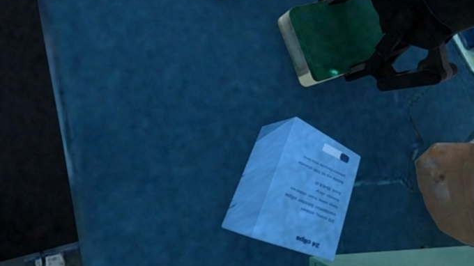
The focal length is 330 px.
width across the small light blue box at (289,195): 0.088 meters
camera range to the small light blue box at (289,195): 0.234 meters
